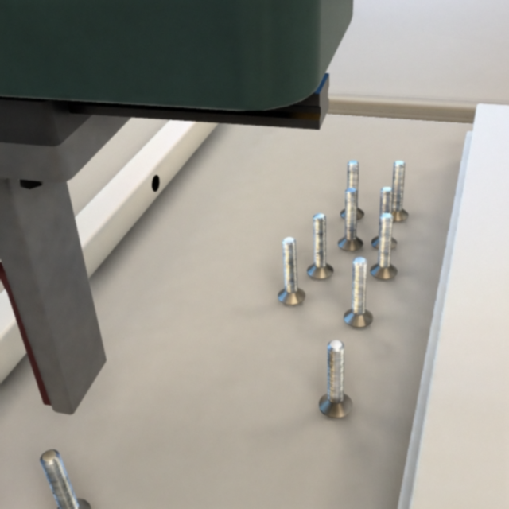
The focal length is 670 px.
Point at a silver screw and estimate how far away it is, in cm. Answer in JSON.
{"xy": [352, 242], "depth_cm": 27.0}
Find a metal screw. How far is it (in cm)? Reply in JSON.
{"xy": [65, 502], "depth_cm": 17.3}
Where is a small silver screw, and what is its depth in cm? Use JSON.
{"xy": [332, 399], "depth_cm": 20.1}
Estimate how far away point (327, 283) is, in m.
0.255
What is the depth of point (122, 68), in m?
0.081
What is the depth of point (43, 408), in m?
0.213
